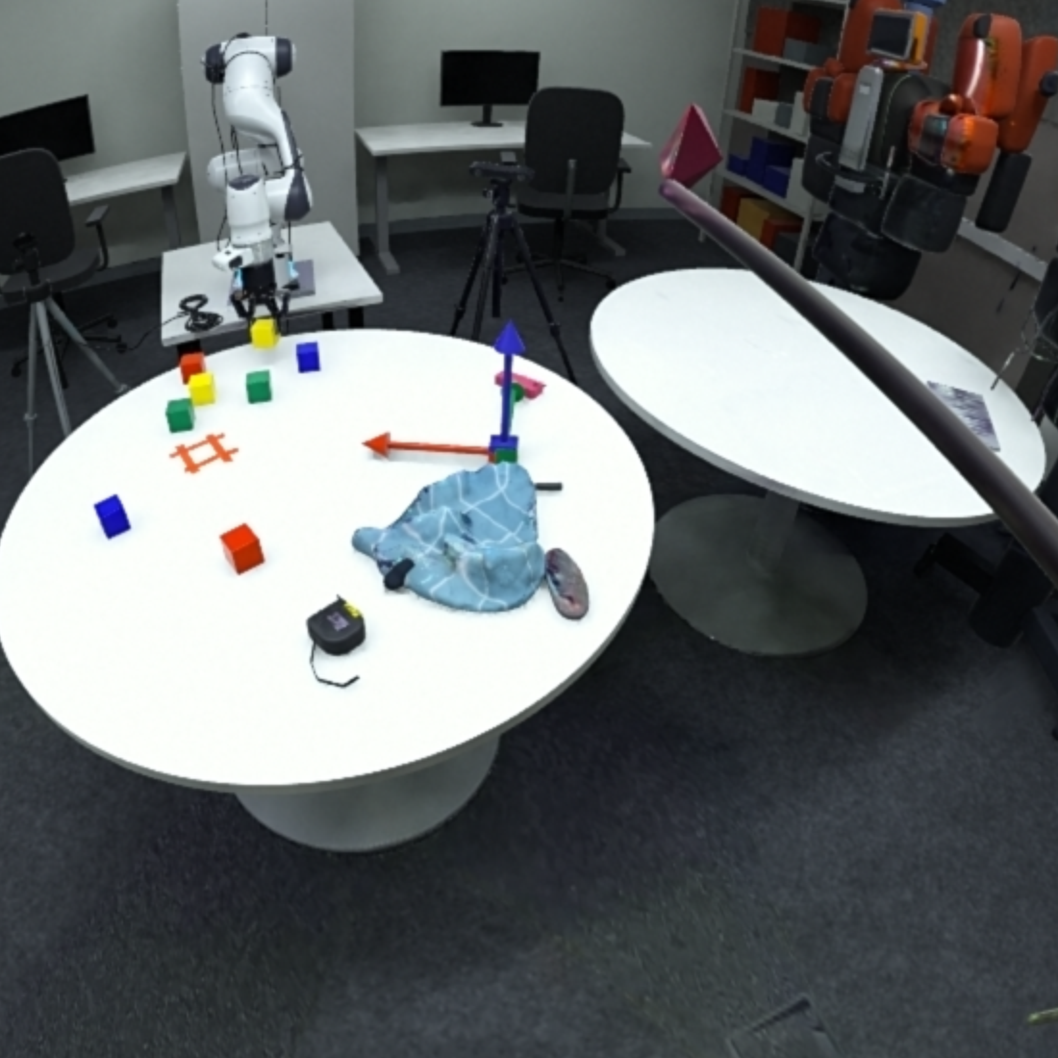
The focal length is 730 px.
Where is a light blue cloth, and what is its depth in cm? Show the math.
Position in the image: (493, 508)
Endpoints: (369, 556), (538, 531)
Size in the image = sqrt((538 - 369)**2 + (556 - 531)**2) = 171 px
True size ~ 26.1 cm
Distance from the camera = focal length * true size / size in the image = 730 * 26.1 / 171 = 111.4 cm
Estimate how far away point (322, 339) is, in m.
1.62
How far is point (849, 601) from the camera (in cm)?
212.6
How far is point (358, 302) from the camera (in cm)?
184.8
